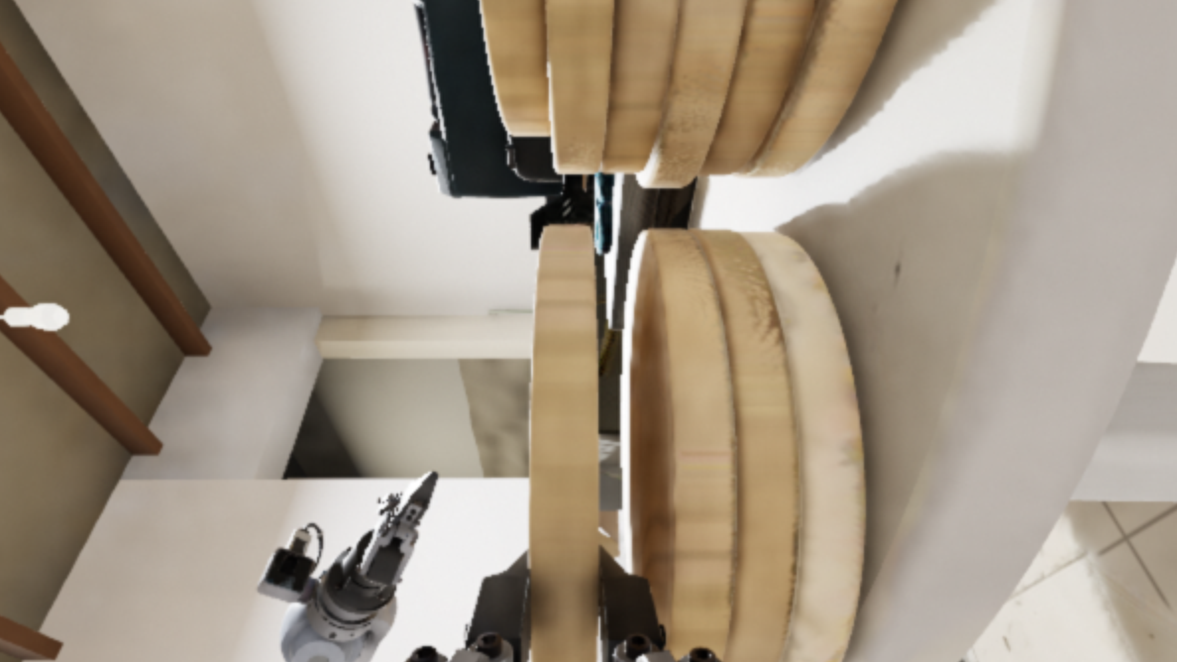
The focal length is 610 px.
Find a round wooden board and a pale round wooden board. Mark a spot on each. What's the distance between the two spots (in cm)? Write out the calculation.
Round wooden board: pixel (559, 520), depth: about 16.4 cm
Pale round wooden board: pixel (843, 458), depth: about 18.4 cm
Offset in the image plane: about 8.7 cm
Depth offset = 18.4 - 16.4 = 2.0 cm
Distance = sqrt(offset in the image plane^2 + depth offset^2) = sqrt(8.7^2 + 2.0^2) = 8.9 cm
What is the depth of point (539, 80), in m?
0.20
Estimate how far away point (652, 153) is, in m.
0.23
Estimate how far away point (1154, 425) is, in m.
0.25
